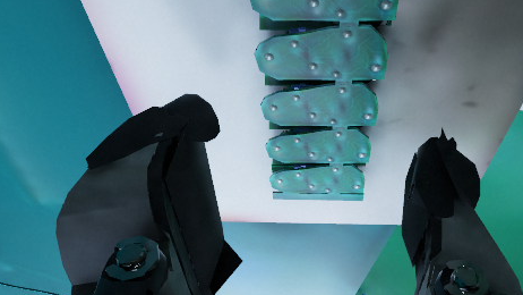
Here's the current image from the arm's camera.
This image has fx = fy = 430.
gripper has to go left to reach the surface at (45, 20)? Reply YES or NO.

YES

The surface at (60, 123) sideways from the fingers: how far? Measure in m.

Roughly 0.098 meters to the left.

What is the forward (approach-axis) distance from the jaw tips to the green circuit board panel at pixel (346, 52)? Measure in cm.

About 1.4 centimeters along the axis.

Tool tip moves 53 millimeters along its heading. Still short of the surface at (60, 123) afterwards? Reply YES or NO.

NO

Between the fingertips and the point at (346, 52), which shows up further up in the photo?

The point at (346, 52) is further up in the photo.

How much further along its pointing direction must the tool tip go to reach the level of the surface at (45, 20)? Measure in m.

Roughly 0.026 meters.

